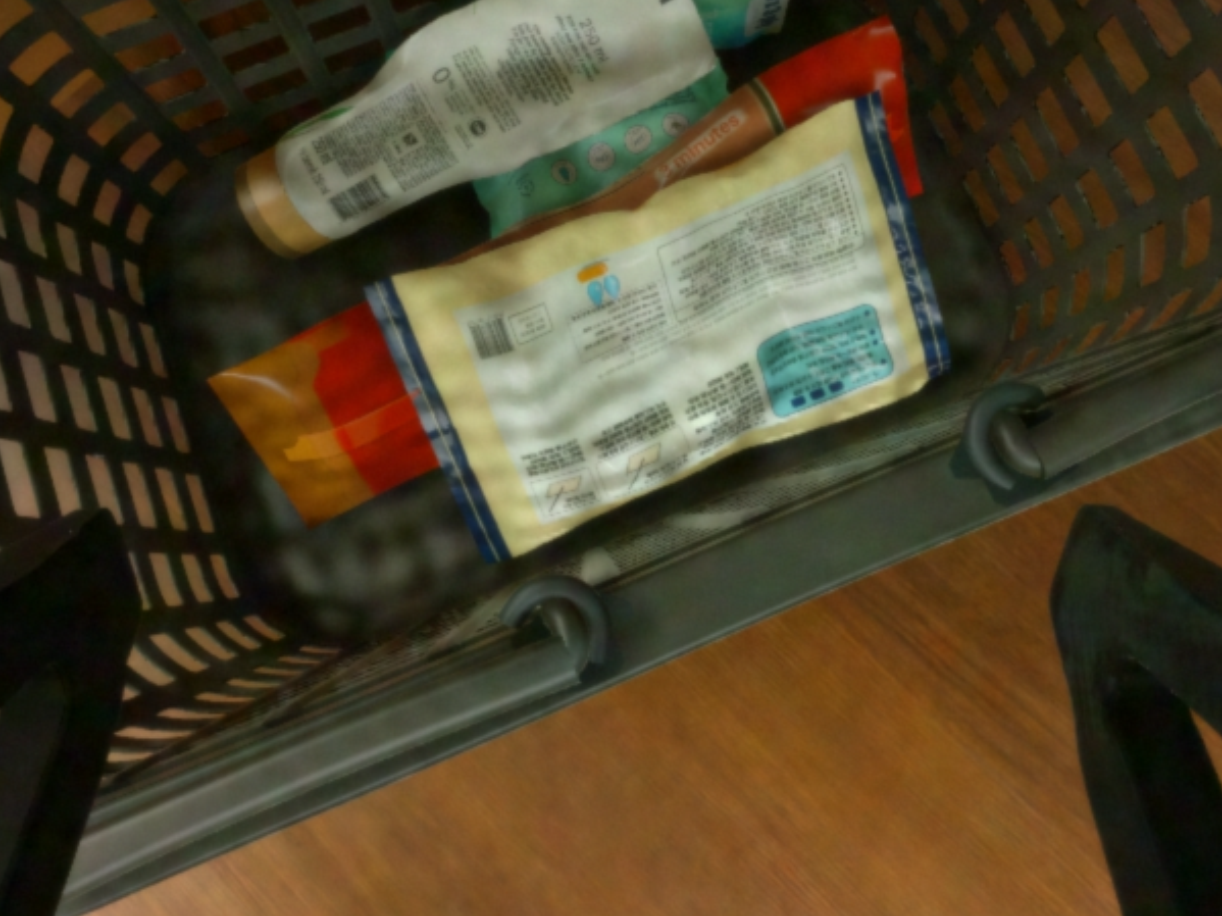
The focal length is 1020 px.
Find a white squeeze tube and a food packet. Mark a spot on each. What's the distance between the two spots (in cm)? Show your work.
White squeeze tube: at (588, 5), depth ≈ 40.8 cm
Food packet: at (284, 400), depth ≈ 38.1 cm
Difference across the image ≈ 19.4 cm
Depth difference = 40.8 - 38.1 = 2.7 cm
Total distance = sqrt(difference across the image^2 + depth difference^2) = sqrt(19.4^2 + 2.7^2) = 19.6 cm
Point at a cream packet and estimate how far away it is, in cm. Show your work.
Location: (537, 380)
Opposite edges: (424, 427), (919, 236)
Size in the image = sqrt((919 - 424)^2 + (427 - 236)^2) = 531 px
Physical size ≈ 21.5 cm
Depth = focal length * physical size / size in the image = 1020 * 21.5 / 531 = 41.3 cm
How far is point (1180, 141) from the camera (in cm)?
51.3
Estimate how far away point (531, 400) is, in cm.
39.3
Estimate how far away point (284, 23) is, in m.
0.406
